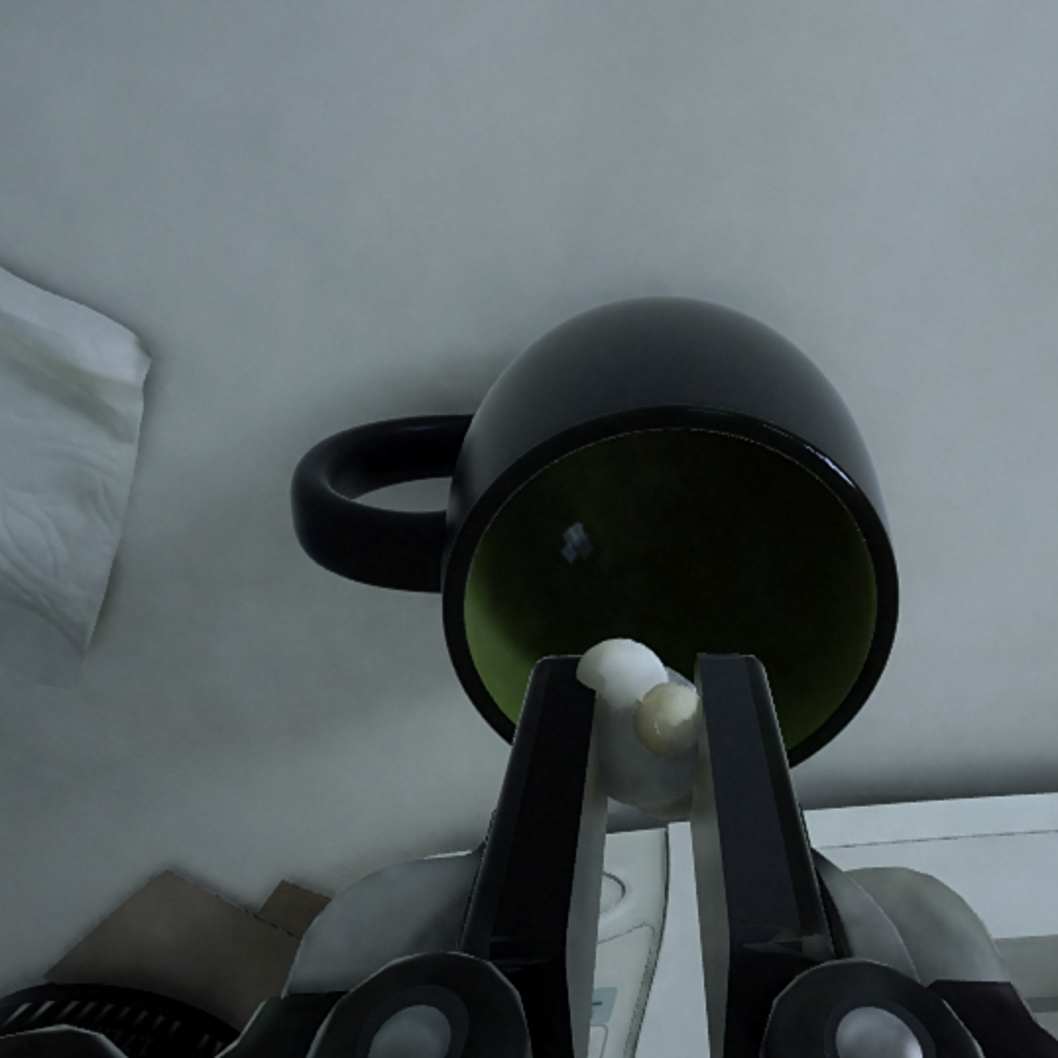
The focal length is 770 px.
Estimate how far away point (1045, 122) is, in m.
0.20
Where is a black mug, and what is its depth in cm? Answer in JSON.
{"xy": [663, 520], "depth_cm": 24.6}
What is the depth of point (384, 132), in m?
0.20
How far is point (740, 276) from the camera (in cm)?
22.1
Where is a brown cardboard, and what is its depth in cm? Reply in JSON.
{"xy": [170, 917], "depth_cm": 33.7}
